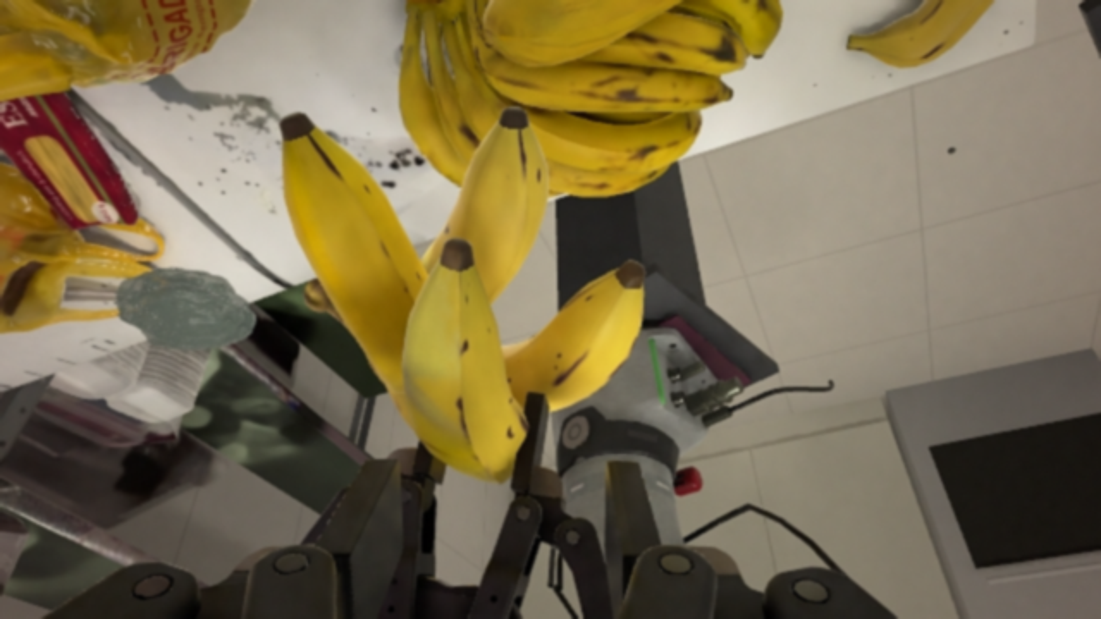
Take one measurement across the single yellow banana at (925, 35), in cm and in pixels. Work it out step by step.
Actual span ≈ 3.6 cm
Edges: (915, 12), (936, 58)
Apparent span = √((936 - 915)² + (58 - 12)²) = 51 px
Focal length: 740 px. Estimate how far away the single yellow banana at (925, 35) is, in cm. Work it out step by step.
Depth = focal length · actual span / apparent span = 740 · 3.6 / 51 = 52.2 cm
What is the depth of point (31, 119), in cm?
58.1
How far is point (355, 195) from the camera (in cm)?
22.9
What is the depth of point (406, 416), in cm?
35.3
